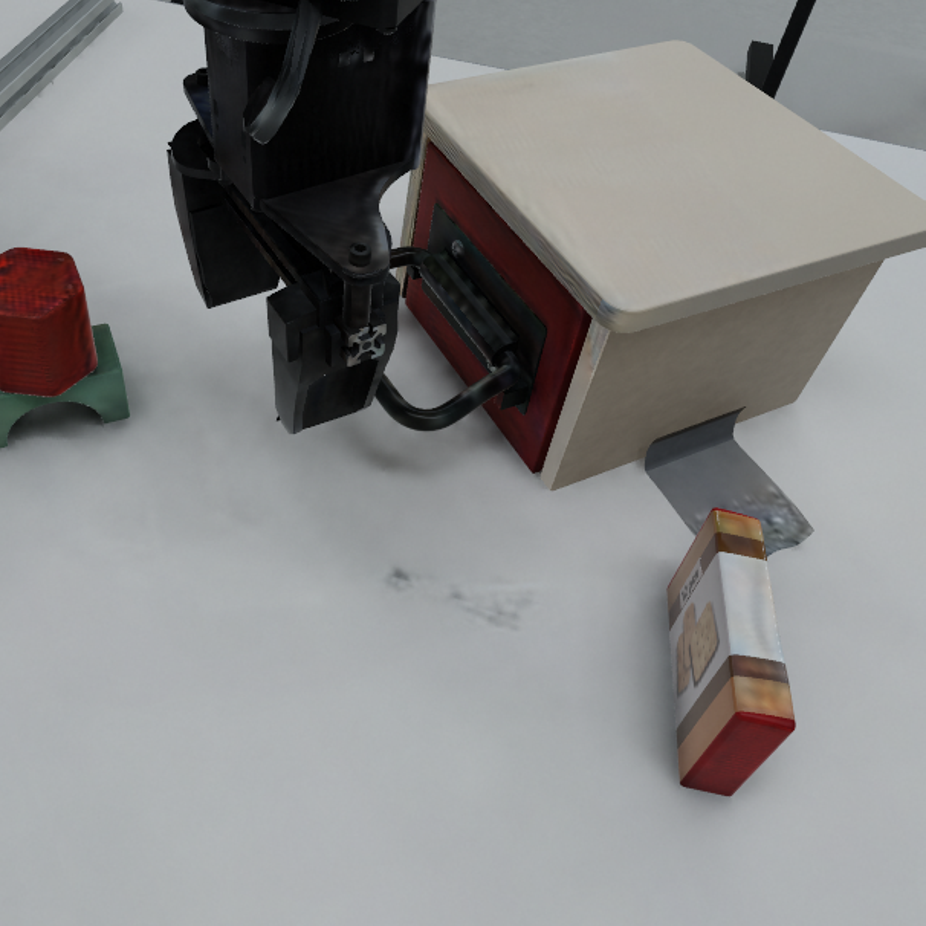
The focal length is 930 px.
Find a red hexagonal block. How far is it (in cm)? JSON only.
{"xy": [31, 330], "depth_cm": 32.6}
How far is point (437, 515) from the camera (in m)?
0.361
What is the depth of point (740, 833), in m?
0.284
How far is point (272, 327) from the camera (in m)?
0.227
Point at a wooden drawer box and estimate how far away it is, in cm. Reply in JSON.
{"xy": [651, 214], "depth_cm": 32.8}
